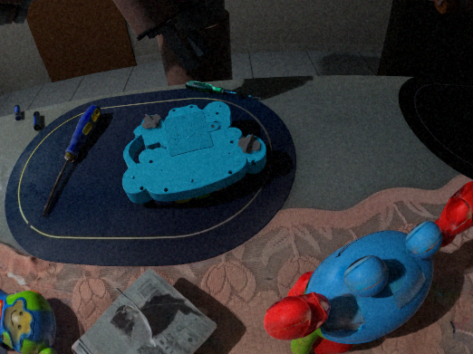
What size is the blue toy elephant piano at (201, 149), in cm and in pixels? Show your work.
Actual size ≈ 15.7 cm
Endpoints: (127, 166), (258, 137)
Apparent size = √((258 − 127)² + (166 − 137)²) = 134 px
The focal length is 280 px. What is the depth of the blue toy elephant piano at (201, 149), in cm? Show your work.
Depth = focal length × actual size / apparent size = 280 × 15.7 / 134 = 32.8 cm
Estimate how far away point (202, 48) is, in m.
0.409
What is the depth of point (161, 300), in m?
0.212
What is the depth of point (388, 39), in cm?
59.8
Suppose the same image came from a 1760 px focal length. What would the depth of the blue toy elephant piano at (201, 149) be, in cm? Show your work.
Depth = focal length × actual size / apparent size = 1760 × 15.7 / 134 = 206.2 cm
